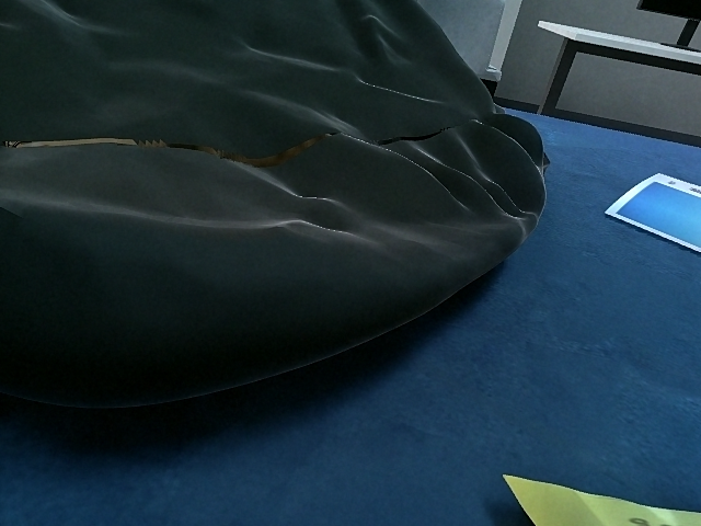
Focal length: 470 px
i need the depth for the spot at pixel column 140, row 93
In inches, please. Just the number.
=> 5.8
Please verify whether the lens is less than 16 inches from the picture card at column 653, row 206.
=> yes
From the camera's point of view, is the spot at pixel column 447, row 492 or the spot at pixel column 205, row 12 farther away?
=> spot at pixel column 205, row 12
